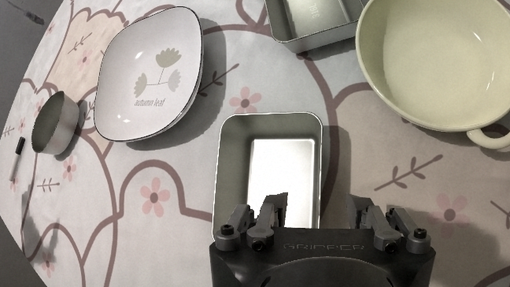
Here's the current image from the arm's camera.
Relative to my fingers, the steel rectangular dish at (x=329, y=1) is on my right.
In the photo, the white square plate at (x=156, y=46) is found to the left of the gripper.
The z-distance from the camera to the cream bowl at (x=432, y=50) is 306 millimeters.
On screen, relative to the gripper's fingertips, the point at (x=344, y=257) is lower.
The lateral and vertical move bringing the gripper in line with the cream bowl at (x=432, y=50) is 130 millimeters to the right and 128 millimeters up.
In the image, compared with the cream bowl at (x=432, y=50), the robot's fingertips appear lower.
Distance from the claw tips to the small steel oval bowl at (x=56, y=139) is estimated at 421 millimeters.
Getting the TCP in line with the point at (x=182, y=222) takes 150 millimeters to the left and 66 millimeters down.
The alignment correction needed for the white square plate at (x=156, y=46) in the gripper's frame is 227 millimeters to the left and 153 millimeters up.
